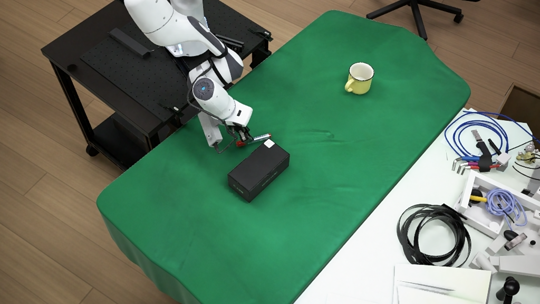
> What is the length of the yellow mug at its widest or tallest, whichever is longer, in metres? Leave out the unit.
0.12
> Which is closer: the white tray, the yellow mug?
white tray
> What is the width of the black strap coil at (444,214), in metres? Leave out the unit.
0.23
